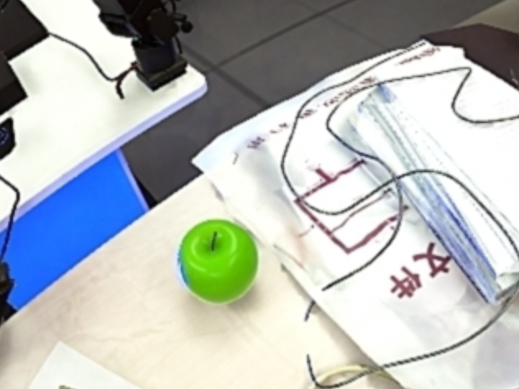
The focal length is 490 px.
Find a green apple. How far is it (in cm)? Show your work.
Location: (219, 271)
Endpoints: (218, 218), (218, 303)
Span in pixels = 303 - 218 = 85 px
Real span ≈ 8.0 cm
Depth = focal length × real span / span in pixels = 490 × 8.0 / 85 = 46.1 cm
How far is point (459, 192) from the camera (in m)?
0.463
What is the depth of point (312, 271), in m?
0.485
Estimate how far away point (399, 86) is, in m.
0.562
